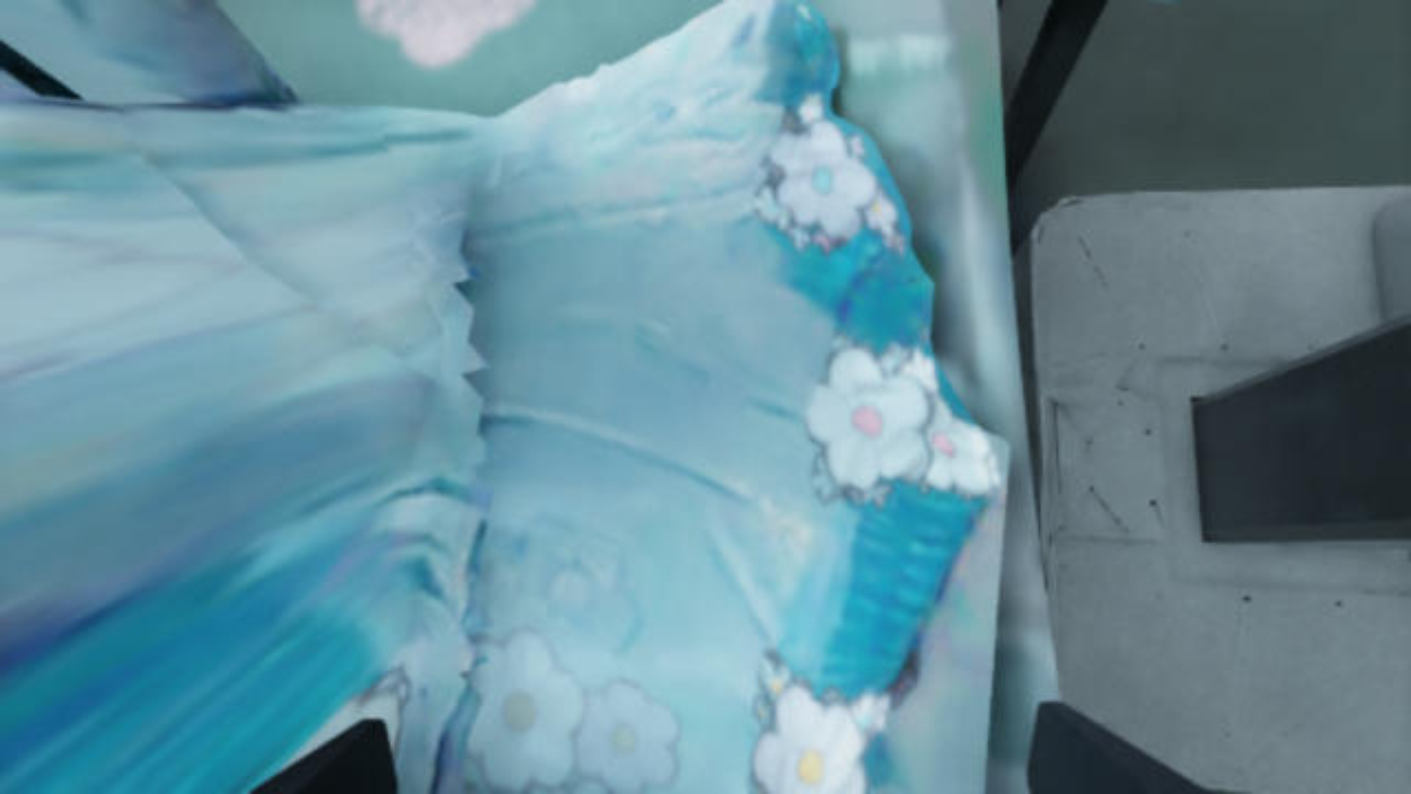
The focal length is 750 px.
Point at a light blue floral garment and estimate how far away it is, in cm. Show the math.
Location: (693, 627)
Opposite edges: (480, 396), (956, 396)
Apparent size = 956 - 480 = 476 px
Physical size: about 8.1 cm
Depth = focal length * physical size / apparent size = 750 * 8.1 / 476 = 12.8 cm
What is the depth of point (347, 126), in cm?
10.8
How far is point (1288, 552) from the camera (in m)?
0.61
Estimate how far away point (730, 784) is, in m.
0.12
